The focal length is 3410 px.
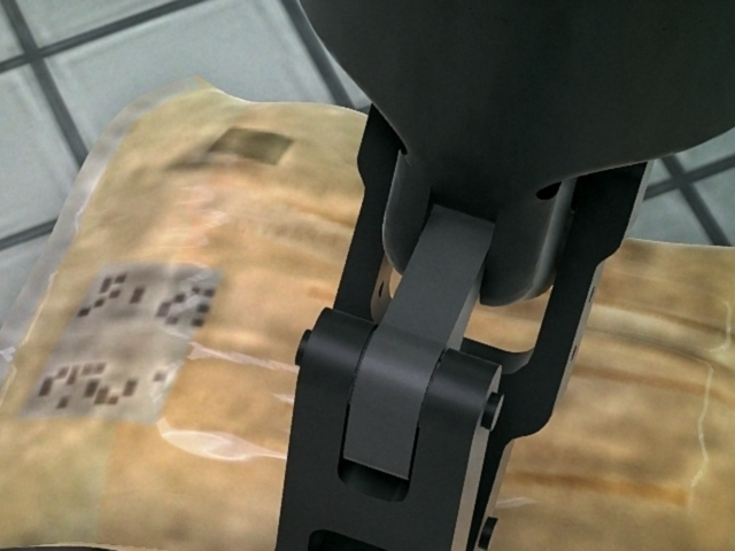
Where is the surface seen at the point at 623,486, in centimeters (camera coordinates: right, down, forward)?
(4.0, 3.3, 52.9)

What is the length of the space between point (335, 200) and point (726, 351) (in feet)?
0.228

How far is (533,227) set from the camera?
449mm

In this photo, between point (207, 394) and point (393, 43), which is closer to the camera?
point (393, 43)

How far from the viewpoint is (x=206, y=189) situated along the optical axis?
0.566m

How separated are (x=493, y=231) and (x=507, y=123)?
26 mm

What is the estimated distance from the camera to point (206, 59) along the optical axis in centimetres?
62.1

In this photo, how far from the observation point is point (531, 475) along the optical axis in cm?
52.9

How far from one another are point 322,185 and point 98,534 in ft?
0.229

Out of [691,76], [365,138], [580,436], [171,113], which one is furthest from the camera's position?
[171,113]

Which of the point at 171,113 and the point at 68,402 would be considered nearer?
the point at 68,402

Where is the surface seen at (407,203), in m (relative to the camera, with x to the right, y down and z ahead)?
(0.005, -0.010, 0.451)

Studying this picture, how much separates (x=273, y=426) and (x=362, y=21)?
0.120 meters

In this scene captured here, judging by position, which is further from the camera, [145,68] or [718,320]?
[145,68]

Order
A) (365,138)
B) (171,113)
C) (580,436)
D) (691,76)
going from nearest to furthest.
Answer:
(691,76) < (365,138) < (580,436) < (171,113)

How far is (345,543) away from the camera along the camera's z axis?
47.6 centimetres

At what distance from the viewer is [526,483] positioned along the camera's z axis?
1.733 feet

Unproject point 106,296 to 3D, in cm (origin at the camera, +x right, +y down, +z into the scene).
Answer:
(-4.3, 0.3, 55.9)

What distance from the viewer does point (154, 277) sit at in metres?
0.556

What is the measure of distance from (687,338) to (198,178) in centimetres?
8.7

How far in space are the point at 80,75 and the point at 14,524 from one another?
0.109 meters

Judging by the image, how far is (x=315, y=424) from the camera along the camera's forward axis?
1.458ft

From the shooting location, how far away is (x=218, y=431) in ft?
1.761
